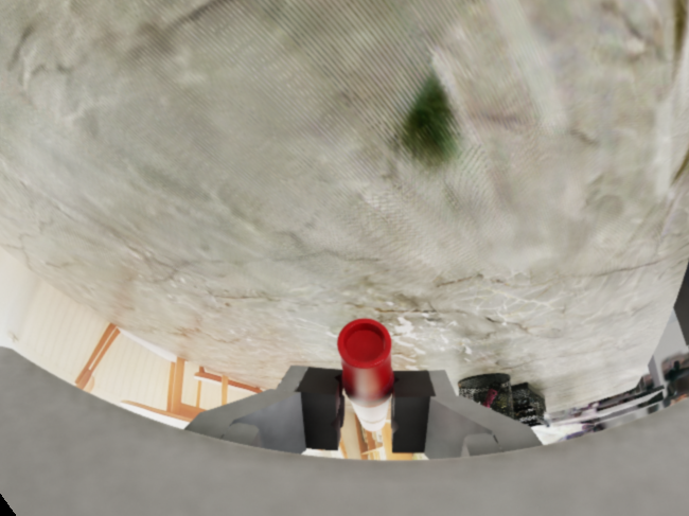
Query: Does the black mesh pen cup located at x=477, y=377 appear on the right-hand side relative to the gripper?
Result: yes
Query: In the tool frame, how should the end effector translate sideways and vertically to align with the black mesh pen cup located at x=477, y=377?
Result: Move 138 mm right and 165 mm down.
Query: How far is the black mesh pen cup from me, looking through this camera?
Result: Close to 401 mm.
